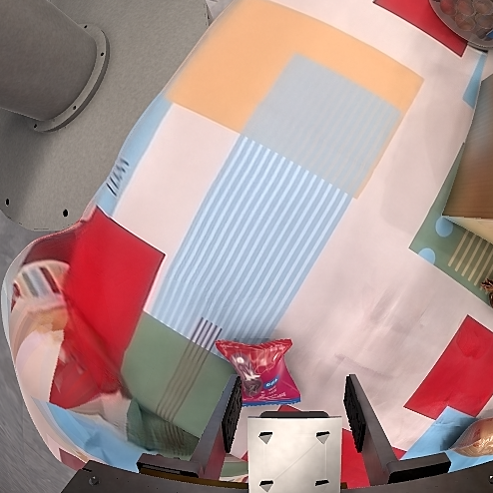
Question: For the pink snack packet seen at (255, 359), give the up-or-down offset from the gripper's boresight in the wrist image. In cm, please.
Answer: 0.9cm up

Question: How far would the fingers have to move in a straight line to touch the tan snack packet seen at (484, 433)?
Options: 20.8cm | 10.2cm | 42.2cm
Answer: 20.8cm

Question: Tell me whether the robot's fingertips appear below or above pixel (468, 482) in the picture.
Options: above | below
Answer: above

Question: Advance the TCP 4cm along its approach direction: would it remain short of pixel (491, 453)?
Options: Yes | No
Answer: No

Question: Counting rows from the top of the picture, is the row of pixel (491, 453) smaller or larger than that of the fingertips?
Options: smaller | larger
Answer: larger

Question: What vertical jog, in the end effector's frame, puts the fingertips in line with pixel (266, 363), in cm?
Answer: 0.6cm up

